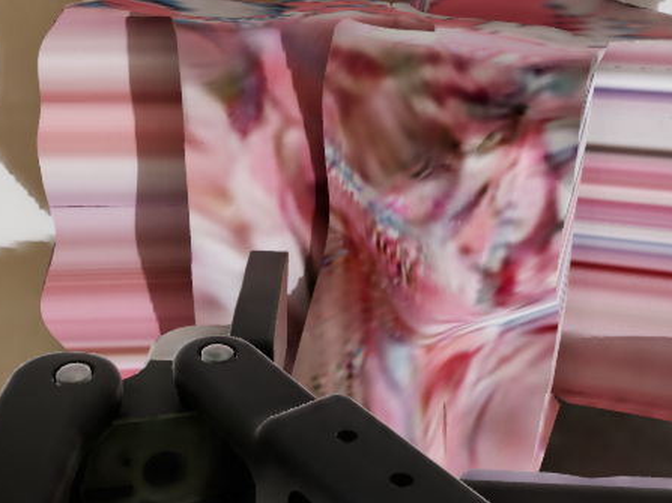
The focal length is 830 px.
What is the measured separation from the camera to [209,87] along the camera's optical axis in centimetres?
19.3

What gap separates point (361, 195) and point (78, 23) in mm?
97

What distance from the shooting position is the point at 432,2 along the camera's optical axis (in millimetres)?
240

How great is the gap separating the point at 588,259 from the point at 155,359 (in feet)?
0.513

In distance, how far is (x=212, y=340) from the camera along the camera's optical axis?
11.8cm

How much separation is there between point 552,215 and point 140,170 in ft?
0.408

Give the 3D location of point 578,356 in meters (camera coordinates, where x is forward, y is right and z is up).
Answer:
(0.256, 0.074, -0.032)

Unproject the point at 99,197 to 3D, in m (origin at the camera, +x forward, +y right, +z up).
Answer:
(0.246, -0.069, 0.016)

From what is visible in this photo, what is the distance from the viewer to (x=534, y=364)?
8.33 inches

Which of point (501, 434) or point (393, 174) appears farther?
point (501, 434)

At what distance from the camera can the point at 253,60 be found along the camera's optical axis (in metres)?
0.198

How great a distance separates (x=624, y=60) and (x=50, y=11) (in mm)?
188

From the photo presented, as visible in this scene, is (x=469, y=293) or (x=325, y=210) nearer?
(x=469, y=293)

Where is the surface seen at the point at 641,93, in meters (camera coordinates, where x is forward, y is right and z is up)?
(0.223, 0.082, 0.042)

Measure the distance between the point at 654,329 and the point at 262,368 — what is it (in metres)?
0.170

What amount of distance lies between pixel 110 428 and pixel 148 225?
0.148 meters

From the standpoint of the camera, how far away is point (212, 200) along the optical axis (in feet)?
0.657

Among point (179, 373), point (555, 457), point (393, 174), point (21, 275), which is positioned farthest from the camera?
point (21, 275)

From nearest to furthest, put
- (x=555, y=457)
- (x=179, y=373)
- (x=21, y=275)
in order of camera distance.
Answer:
(x=179, y=373) < (x=555, y=457) < (x=21, y=275)

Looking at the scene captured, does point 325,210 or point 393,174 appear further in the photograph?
point 325,210

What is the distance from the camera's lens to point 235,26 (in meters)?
0.200

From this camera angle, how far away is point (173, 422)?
110 mm

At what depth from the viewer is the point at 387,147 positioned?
0.562 ft
